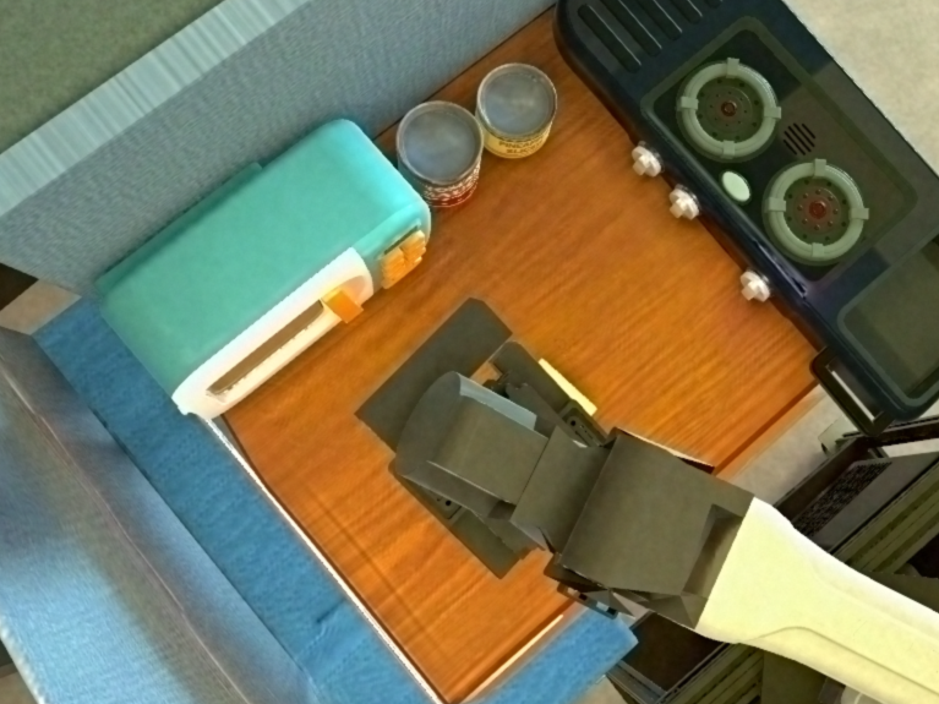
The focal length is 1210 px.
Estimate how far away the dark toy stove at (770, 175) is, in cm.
105.4
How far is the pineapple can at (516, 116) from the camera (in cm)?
102.1
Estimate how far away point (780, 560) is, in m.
0.546
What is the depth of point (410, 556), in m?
0.961
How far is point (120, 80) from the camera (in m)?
0.684
